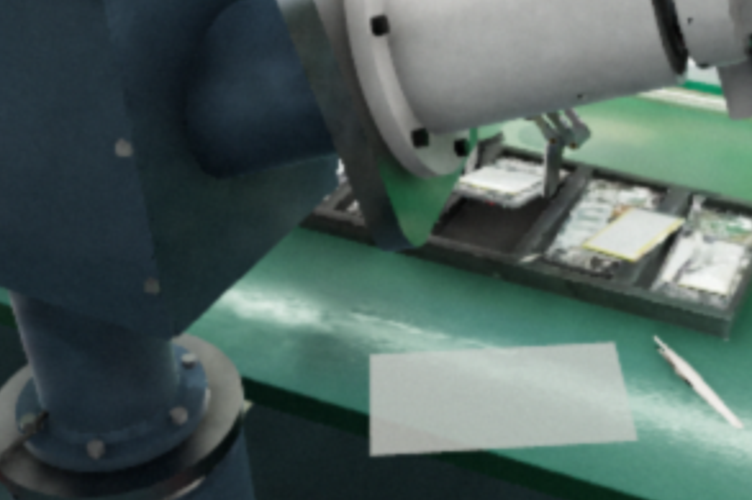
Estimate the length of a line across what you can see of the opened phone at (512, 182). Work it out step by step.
Physical size ≈ 7.2 cm
Edges: (467, 173), (541, 189)
Size in pixels = √((541 − 467)² + (189 − 173)²) = 76 px
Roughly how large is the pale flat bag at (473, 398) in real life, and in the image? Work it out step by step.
Physical size ≈ 20.6 cm
Edges: (370, 405), (625, 390)
Size in pixels = √((625 − 370)² + (405 − 390)²) = 255 px
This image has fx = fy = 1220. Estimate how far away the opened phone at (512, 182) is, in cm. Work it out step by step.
Distance = focal length × physical size / size in pixels = 1220 × 7.2 / 76 = 115.6 cm
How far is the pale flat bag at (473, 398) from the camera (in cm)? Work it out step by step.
Distance = focal length × physical size / size in pixels = 1220 × 20.6 / 255 = 98.6 cm
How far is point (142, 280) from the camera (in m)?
0.573
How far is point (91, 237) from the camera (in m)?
0.572
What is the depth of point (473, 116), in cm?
53.3
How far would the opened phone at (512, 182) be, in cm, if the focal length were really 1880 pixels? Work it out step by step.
Distance = focal length × physical size / size in pixels = 1880 × 7.2 / 76 = 178.1 cm
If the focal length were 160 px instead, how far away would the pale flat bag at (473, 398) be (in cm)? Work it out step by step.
Distance = focal length × physical size / size in pixels = 160 × 20.6 / 255 = 12.9 cm
